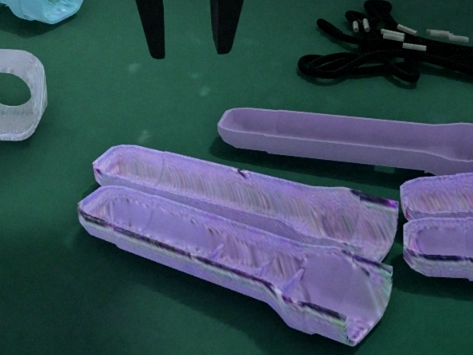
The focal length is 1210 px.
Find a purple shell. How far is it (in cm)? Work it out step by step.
Pixel: (313, 297)
Endpoints: (77, 208), (385, 310)
Apparent size = √((385 - 77)² + (310 - 208)²) = 324 px
True size ≈ 9.1 cm
Depth = focal length · true size / apparent size = 1210 · 9.1 / 324 = 34.0 cm
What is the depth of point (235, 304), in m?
0.317
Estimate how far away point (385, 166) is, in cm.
37.0
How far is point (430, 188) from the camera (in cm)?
34.6
